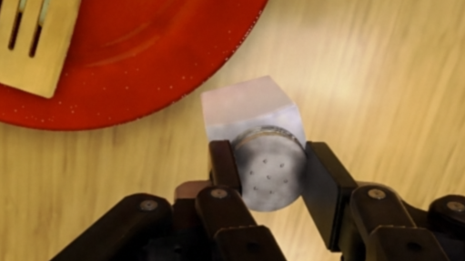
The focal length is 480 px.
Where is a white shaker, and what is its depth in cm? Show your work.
Pixel: (251, 98)
Edges: (204, 124), (298, 110)
Size in the image = √((298 - 204)² + (124 - 110)²) = 95 px
Physical size ≈ 3.5 cm
Distance from the camera = focal length · physical size / size in the image = 480 · 3.5 / 95 = 17.7 cm
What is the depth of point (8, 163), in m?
0.328
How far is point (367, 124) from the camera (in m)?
0.323
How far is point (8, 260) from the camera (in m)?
0.358
